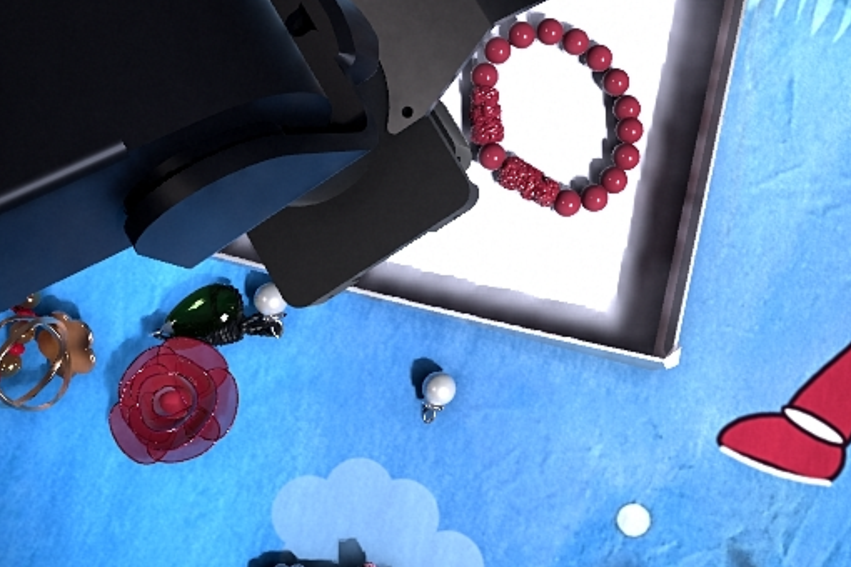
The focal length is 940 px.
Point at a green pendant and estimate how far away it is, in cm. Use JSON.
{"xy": [201, 317], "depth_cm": 37.1}
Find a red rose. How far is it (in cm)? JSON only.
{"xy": [162, 422], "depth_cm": 36.2}
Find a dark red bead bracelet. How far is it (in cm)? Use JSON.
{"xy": [618, 79], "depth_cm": 40.5}
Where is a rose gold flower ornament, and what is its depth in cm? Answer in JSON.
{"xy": [65, 336], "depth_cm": 36.2}
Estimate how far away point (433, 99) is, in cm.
26.4
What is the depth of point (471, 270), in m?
0.39
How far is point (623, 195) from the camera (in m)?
0.41
